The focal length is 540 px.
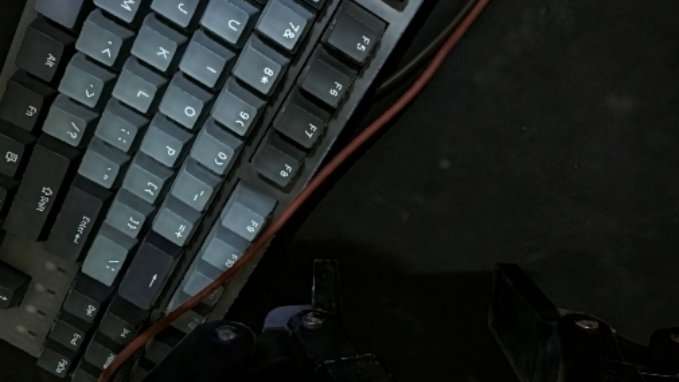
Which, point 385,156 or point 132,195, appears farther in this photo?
point 385,156

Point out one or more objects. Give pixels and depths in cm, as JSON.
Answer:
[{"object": "keyboard cable", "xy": [437, 39], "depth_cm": 22.1}, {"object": "red mouse cable", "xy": [378, 124], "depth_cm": 22.5}]

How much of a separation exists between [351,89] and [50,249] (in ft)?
0.49

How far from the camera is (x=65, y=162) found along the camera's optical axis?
0.716 feet

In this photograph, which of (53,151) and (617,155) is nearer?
(53,151)

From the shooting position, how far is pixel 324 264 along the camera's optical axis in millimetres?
159

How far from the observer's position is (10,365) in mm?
299

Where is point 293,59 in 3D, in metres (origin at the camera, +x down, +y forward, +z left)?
(-0.052, 0.212, 0.018)

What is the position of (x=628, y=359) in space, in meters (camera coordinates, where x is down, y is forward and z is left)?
(0.037, 0.120, -0.063)

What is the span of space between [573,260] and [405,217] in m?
0.09

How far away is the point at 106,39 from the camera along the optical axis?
0.651 feet

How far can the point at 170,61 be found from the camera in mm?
201

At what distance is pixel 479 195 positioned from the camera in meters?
0.25

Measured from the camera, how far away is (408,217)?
259mm

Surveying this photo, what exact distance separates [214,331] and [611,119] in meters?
0.20

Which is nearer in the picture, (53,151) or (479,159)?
(53,151)

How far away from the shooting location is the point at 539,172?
24.9 cm

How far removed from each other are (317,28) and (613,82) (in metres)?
0.13
